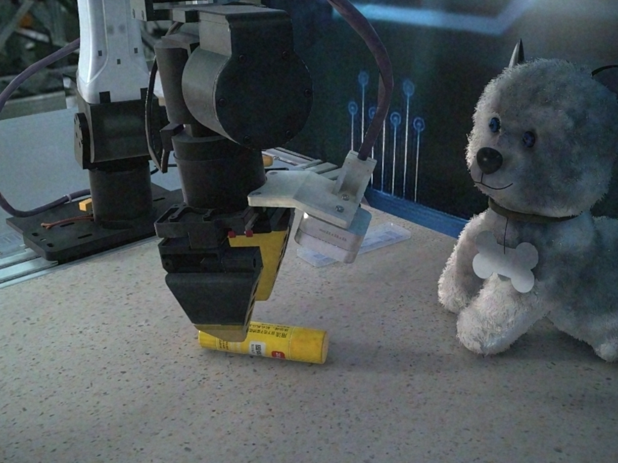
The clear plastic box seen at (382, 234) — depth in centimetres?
76.4
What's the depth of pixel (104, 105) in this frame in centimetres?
68.4
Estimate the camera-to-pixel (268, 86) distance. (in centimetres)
38.9
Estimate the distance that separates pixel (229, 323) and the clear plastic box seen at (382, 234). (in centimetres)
31.6
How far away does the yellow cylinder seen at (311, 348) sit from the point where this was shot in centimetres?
54.4
